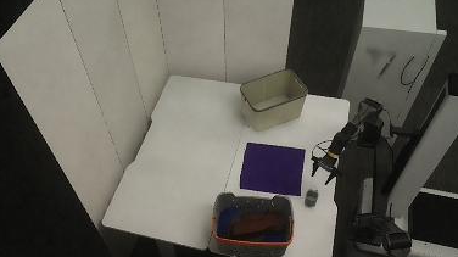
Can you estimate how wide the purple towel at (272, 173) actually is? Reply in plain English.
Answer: 34 centimeters wide.
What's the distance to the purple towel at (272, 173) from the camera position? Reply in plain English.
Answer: I'd say 232 centimeters.
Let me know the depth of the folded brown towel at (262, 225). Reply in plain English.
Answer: Roughly 199 centimeters from the viewpoint.
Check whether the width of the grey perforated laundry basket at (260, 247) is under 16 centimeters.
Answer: Nope.
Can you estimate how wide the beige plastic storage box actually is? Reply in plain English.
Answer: Looks like 39 centimeters.
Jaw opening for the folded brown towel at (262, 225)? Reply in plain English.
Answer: That'd be about 12 centimeters.
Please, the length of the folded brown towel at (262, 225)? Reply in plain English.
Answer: Best guess, 28 centimeters.
